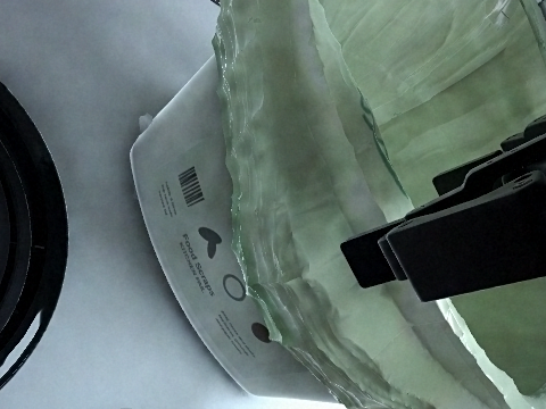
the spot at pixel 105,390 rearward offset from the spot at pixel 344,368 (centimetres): 7.2
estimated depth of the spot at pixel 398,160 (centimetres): 50.8
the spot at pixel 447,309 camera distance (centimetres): 33.3
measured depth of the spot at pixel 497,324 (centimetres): 43.2
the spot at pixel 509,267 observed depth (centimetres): 22.0
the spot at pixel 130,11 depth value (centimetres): 53.5
